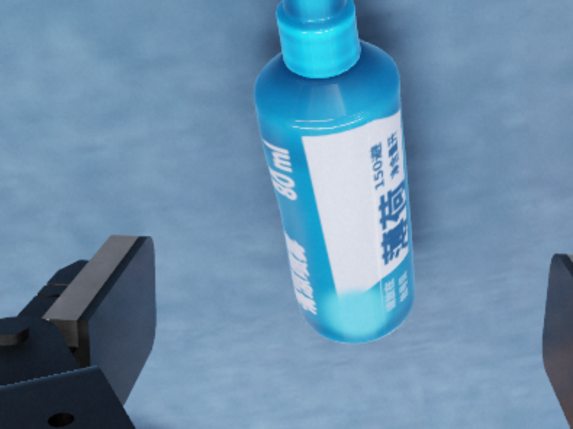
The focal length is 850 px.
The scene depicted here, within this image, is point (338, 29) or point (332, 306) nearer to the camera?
point (338, 29)

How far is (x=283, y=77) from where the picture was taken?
0.24 meters

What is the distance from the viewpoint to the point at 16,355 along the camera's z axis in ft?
0.35

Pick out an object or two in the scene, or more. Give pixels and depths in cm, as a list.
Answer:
- blue spray bottle (345, 231): 26.7 cm

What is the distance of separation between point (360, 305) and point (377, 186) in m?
0.05

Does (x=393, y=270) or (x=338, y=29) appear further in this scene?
(x=393, y=270)

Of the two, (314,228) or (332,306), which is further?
(332,306)

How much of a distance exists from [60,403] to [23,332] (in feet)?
0.08

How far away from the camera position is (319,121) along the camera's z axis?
0.24 meters

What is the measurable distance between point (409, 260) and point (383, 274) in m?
0.02

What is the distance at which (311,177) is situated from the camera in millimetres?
253

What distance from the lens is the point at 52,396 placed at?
8.7 centimetres

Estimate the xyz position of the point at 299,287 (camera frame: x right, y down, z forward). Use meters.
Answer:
(0.005, 0.026, 0.301)

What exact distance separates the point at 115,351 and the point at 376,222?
0.15 metres

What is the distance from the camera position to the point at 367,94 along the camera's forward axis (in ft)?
0.79

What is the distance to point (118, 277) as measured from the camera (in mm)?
131

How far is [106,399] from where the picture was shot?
87mm

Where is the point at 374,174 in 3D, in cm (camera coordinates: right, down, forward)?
(2.7, -1.2, 25.5)
